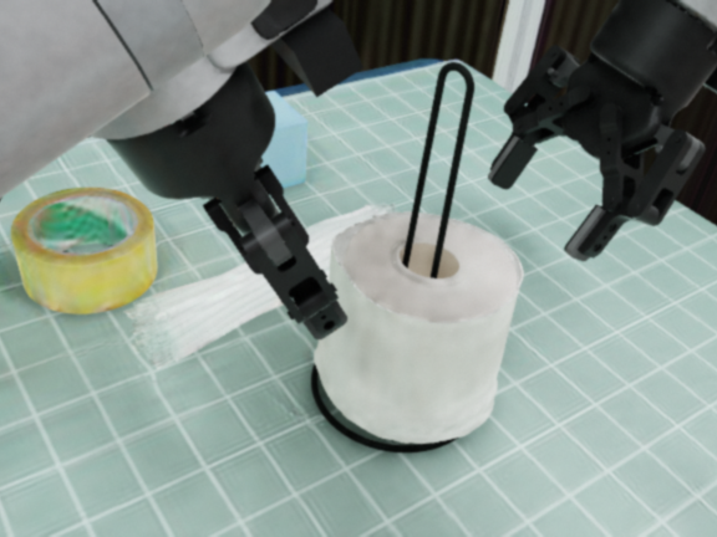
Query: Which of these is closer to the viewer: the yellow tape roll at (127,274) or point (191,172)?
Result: Point (191,172)
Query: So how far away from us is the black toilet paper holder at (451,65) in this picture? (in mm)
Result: 466 mm
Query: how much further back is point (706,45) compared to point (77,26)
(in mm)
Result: 270 mm
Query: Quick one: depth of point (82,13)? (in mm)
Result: 205 mm
